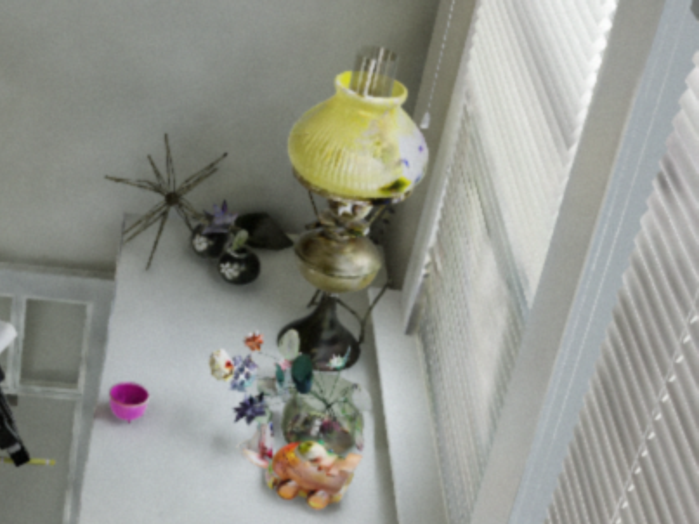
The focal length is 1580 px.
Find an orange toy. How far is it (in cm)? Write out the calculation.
Position in the image: (323, 472)
Edge pixels: (272, 458), (348, 486)
Apparent size = √((348 - 272)² + (486 - 458)²) = 81 px
Real size ≈ 11.0 cm
Depth = focal length × real size / apparent size = 1580 × 11.0 / 81 = 214.6 cm
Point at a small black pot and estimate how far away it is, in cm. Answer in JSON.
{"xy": [243, 269], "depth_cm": 257.9}
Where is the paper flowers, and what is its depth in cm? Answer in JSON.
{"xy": [325, 399], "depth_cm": 224.4}
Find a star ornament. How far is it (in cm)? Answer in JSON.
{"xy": [169, 198], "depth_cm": 260.7}
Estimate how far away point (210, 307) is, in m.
2.543
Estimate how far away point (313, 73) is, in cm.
260.8
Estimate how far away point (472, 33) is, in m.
2.209
